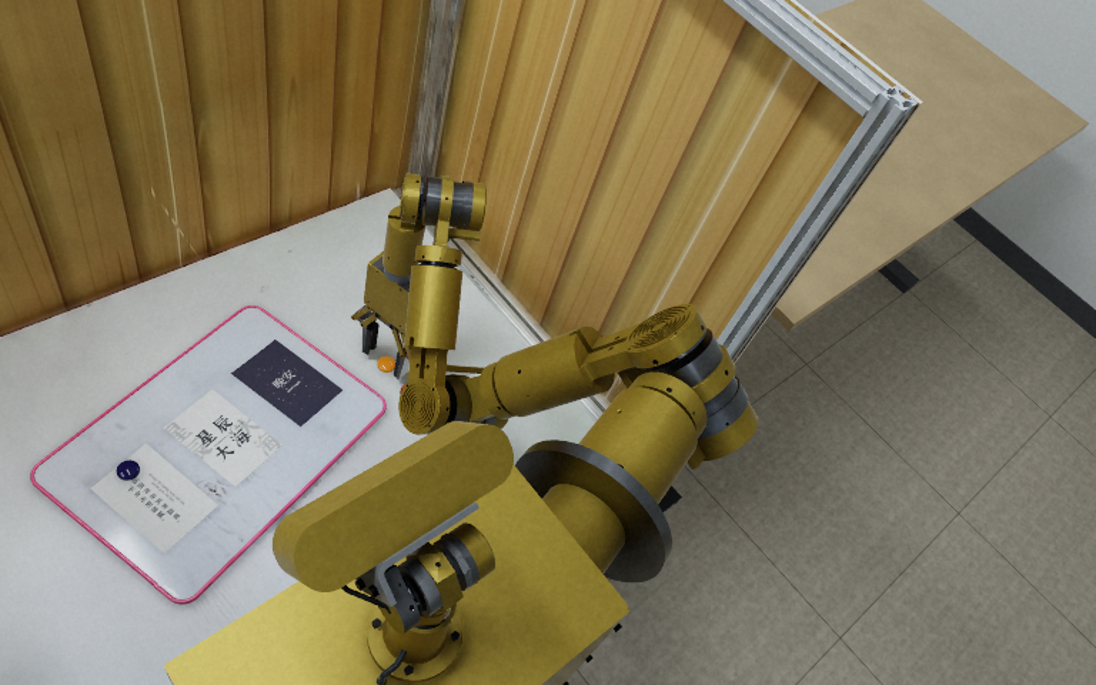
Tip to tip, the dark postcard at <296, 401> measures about 0.14 m.
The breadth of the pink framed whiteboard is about 0.42 m.
